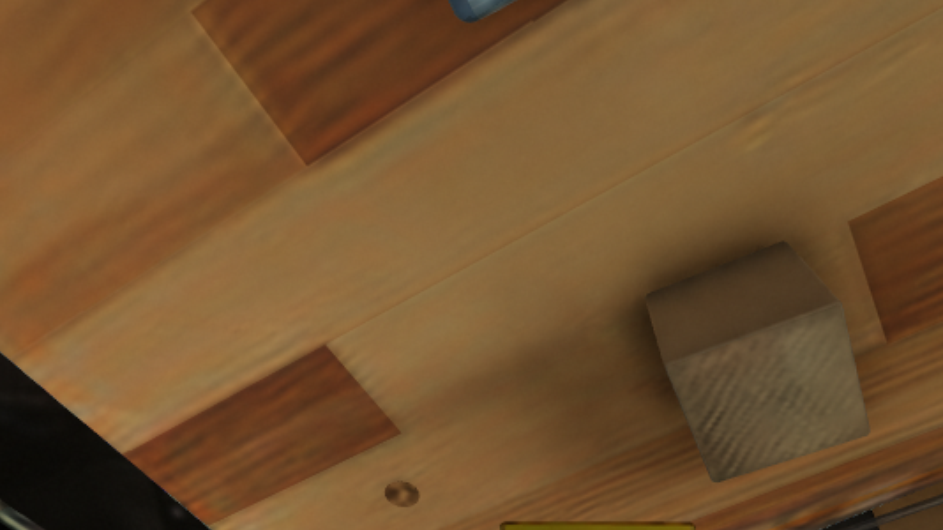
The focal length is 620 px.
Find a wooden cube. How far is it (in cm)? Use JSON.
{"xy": [753, 400], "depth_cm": 10.8}
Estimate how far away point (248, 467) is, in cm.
15.4
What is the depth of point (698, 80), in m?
0.108
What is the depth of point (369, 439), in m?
0.149
